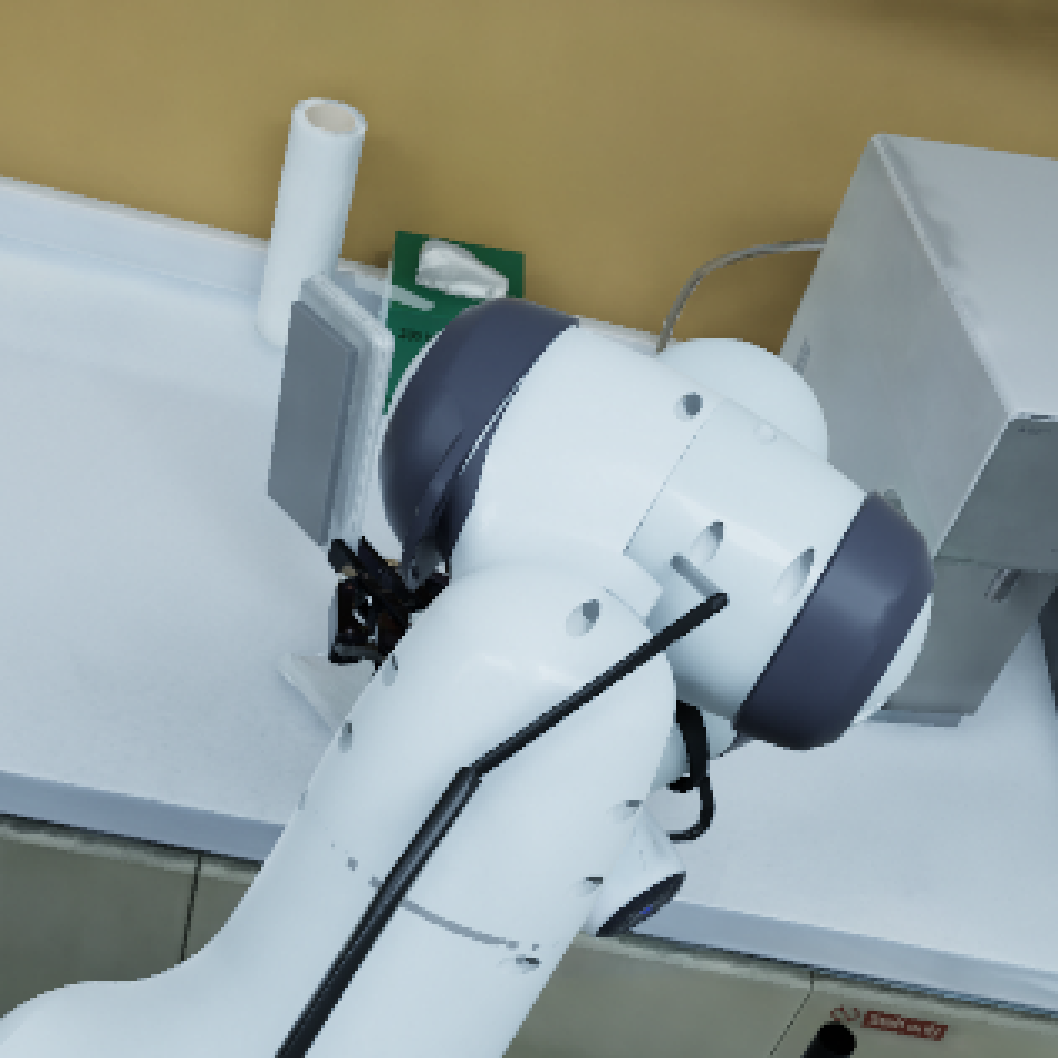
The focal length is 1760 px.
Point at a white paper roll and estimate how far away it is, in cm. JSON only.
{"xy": [319, 239], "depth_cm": 149.1}
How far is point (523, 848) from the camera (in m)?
0.576
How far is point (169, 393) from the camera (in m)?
1.491
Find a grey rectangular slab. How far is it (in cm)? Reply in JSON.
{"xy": [333, 366], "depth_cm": 118.2}
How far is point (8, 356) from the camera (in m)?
1.470
